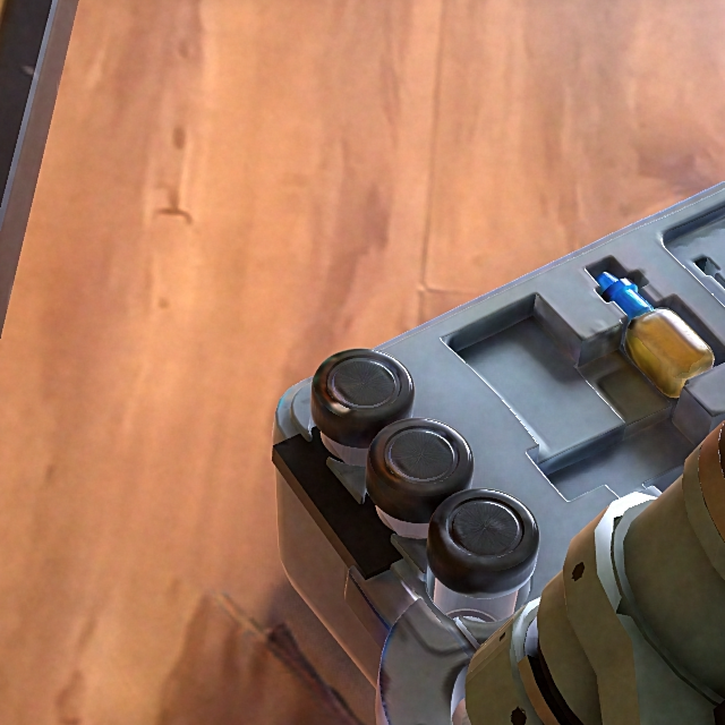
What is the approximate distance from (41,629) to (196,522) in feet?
0.245

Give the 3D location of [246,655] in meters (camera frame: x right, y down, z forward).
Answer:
(-0.042, 0.105, 0.941)

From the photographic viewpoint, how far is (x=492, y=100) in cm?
115.0

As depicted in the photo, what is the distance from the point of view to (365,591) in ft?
2.795

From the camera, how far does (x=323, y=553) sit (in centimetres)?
90.6

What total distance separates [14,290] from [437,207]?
7.17 inches

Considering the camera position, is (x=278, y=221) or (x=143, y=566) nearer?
(x=143, y=566)

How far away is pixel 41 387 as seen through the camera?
3.353 feet

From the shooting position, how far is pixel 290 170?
111.3 cm

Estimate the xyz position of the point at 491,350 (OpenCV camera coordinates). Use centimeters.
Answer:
(4.6, -0.4, 93.6)

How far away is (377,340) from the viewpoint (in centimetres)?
104.9

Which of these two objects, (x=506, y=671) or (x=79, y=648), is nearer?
(x=506, y=671)

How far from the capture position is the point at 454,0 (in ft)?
3.917

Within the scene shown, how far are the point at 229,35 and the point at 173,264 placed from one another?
0.476 feet

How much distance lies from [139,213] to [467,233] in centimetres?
13.7

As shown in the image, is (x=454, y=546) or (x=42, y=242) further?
(x=42, y=242)

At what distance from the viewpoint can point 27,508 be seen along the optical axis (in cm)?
98.1

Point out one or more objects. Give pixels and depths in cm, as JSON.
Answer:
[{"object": "yellow bottle", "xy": [654, 339], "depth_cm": 93.0}]
